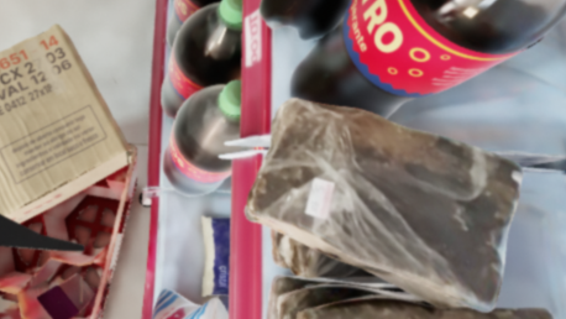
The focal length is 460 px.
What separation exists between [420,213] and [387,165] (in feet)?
0.10

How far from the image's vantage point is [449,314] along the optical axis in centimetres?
28.3

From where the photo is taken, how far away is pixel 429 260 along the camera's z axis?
0.911 feet

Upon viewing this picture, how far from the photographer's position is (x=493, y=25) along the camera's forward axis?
0.22 m

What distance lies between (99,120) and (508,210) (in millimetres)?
359

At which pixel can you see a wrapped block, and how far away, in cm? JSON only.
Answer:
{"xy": [313, 166], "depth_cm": 26.9}

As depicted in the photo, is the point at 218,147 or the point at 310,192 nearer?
the point at 310,192

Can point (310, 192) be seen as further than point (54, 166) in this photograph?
No

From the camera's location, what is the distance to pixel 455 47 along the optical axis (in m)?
0.23

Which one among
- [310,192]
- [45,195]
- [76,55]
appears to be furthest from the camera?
[76,55]

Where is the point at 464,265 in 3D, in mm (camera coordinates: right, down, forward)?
(91, 55, 283)

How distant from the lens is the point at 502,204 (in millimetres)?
297

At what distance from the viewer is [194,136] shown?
1.555ft

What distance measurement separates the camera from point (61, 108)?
0.45 meters

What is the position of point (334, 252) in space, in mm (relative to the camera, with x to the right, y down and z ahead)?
(25, 52, 284)

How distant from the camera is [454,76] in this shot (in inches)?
10.31

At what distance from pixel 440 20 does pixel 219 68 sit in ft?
1.02

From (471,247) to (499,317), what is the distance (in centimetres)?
4.0
